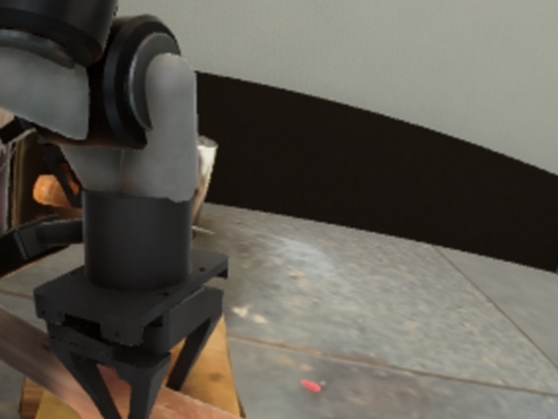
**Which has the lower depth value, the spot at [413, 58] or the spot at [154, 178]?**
the spot at [154, 178]

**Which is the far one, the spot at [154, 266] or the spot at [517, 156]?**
the spot at [517, 156]

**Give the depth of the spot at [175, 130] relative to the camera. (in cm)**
about 20.4 centimetres

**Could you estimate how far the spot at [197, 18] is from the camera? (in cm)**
about 104.7 centimetres

